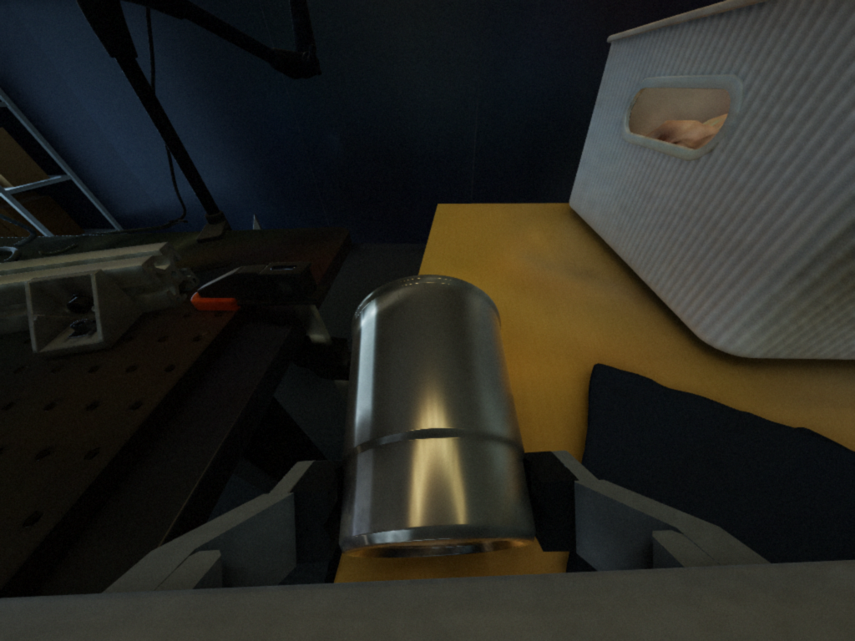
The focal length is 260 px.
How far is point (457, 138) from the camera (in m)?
1.51
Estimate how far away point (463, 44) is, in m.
1.26
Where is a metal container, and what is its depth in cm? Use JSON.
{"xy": [425, 470], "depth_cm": 5.4}
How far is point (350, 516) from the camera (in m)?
0.06
